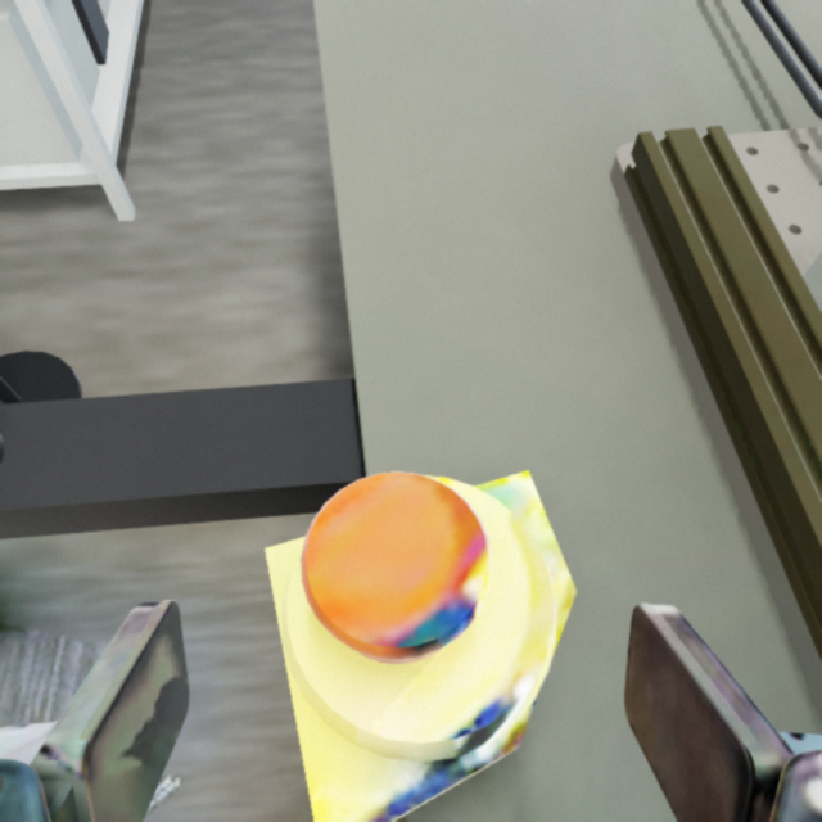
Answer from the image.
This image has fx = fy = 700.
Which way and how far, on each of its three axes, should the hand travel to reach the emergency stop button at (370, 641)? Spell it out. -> left: one centimetre / down: one centimetre / forward: one centimetre
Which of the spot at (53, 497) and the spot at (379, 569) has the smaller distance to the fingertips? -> the spot at (379, 569)
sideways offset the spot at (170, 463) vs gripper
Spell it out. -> left: ten centimetres
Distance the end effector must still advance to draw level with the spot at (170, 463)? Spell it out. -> sixteen centimetres
